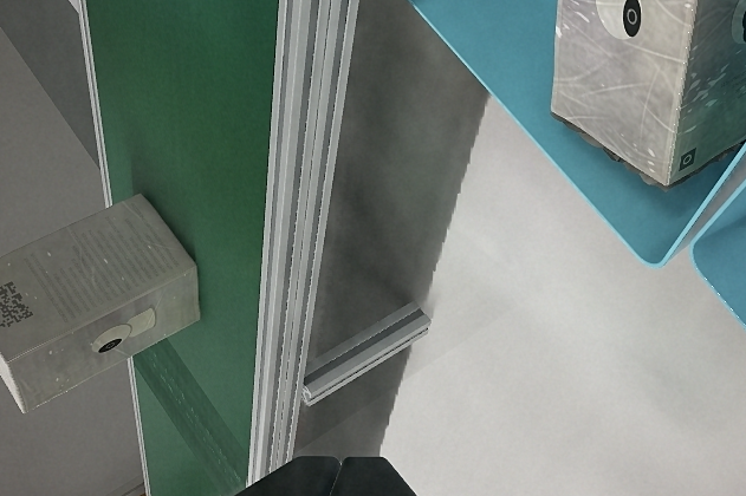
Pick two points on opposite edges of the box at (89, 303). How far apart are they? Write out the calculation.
True size ≈ 12.9 cm
Endpoints: (52, 232), (121, 362)
Size in pixels = √((121 − 52)² + (362 − 232)²) = 147 px
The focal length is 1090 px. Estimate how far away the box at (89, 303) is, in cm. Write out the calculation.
Depth = focal length × true size ÷ size in pixels = 1090 × 12.9 ÷ 147 = 95.7 cm
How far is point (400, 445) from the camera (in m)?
1.262
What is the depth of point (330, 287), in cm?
122.0
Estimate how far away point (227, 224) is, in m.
0.824
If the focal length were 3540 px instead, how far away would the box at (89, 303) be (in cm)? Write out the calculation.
Depth = focal length × true size ÷ size in pixels = 3540 × 12.9 ÷ 147 = 310.7 cm
